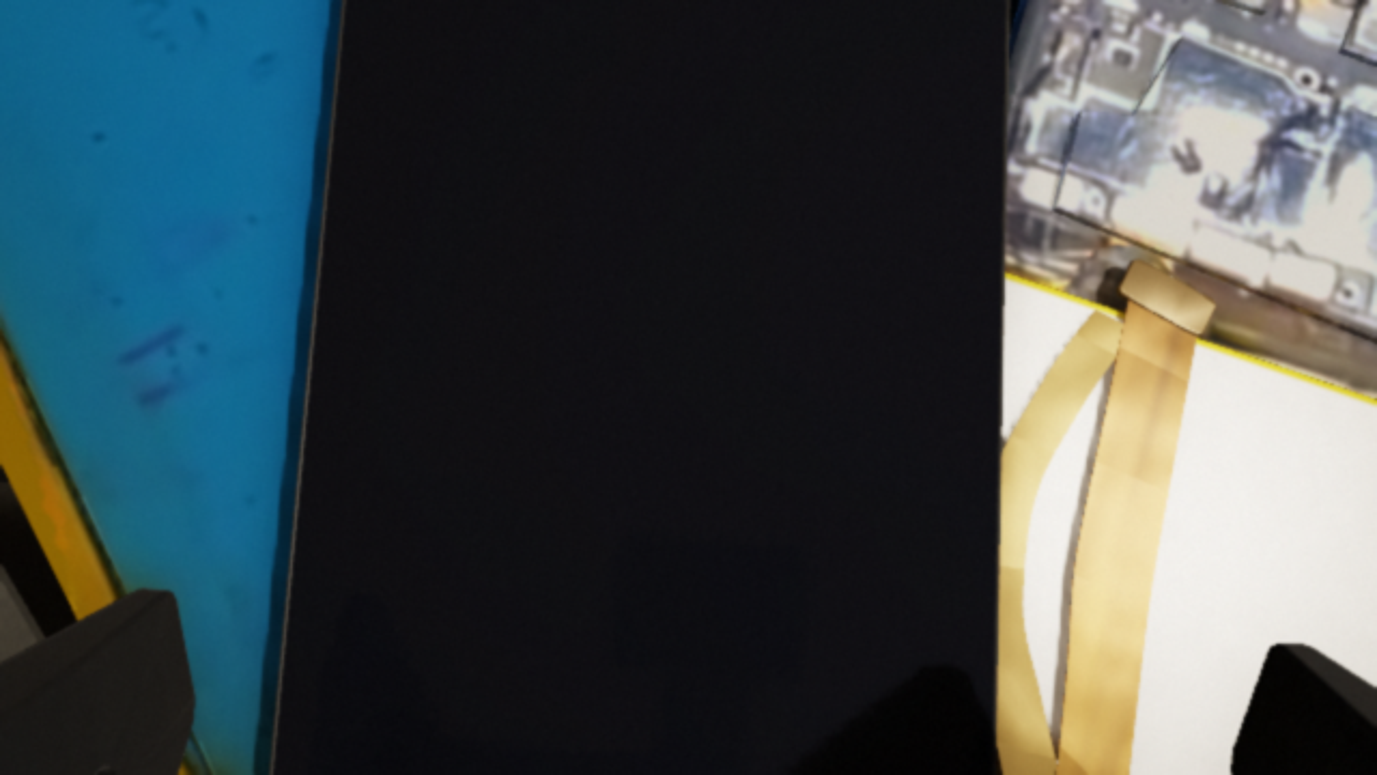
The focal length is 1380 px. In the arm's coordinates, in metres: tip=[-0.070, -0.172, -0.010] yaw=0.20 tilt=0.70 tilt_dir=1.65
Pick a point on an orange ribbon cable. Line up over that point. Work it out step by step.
Orange ribbon cable: at (1169, 326)
Going straight down, the gripper lands at: (675, 655)
Gap right in the picture ≈ 0.054 m
Gap up in the picture ≈ 0.040 m
Picture right, in the arm's axes = (cos(yaw), sin(yaw)) = (cos(0.20), sin(0.20)) = (0.980, 0.199)
Picture up, in the arm's axes = (-sin(yaw), cos(yaw)) = (-0.199, 0.980)
Move = gap right * picture right + gap up * picture up = 0.054 * (0.980, 0.199) + 0.040 * (-0.199, 0.980) = (0.045, 0.050) m
Target = tip + move = (-0.070, -0.172) + (0.045, 0.050) = (-0.025, -0.122) m
Length of the move = sqrt(0.045^2 + 0.050^2) = 0.067 m
Lined up before moving (within 0.02 m)? 0.067 >= 0.02, so no
